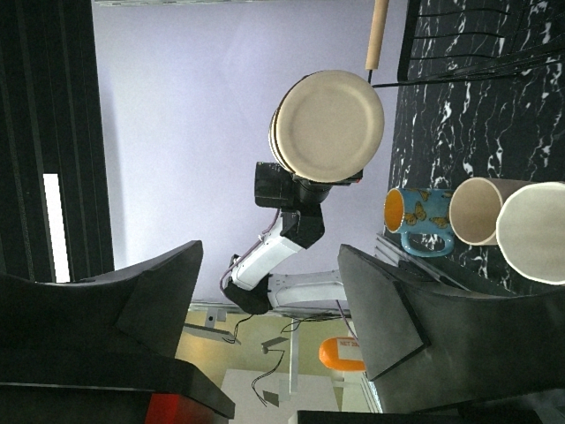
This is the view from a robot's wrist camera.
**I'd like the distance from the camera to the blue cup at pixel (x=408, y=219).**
443 mm.

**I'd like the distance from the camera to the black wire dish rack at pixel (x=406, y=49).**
372 mm.

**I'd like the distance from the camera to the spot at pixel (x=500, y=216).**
257 mm.

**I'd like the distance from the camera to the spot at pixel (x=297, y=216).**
405 mm.

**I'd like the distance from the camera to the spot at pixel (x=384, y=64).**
770 mm.

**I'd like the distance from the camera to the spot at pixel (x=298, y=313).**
887 mm.

